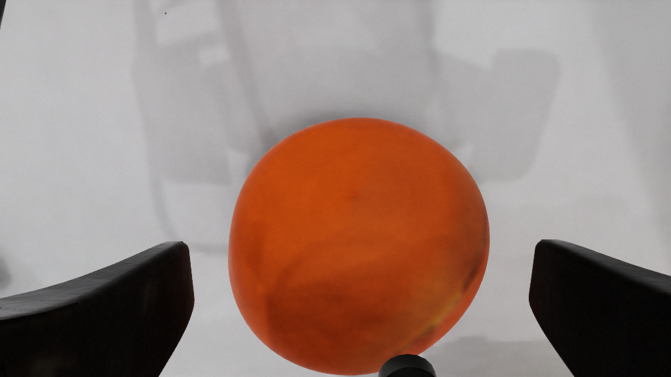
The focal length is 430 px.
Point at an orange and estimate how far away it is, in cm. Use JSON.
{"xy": [343, 271], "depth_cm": 11.2}
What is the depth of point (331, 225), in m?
0.120
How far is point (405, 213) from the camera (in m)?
0.119
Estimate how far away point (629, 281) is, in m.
0.085
